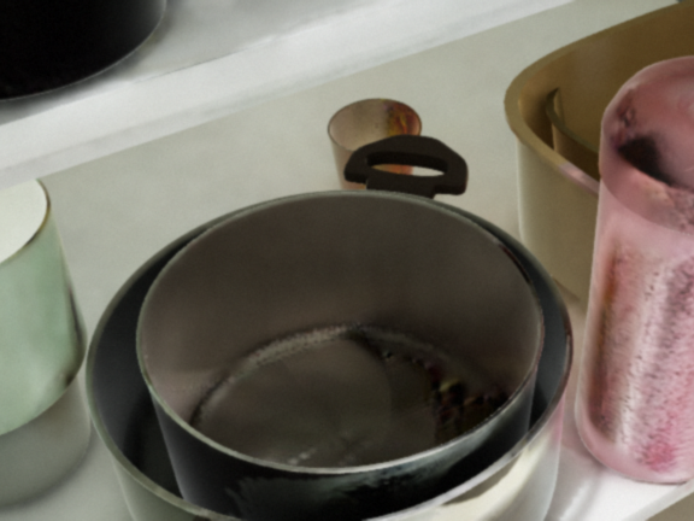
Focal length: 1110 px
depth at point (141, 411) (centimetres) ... 65.0
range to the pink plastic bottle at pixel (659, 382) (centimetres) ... 55.0
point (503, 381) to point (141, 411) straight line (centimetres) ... 21.1
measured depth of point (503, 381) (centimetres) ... 63.6
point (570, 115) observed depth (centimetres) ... 76.8
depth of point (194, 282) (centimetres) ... 61.6
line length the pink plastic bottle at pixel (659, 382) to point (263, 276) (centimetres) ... 23.6
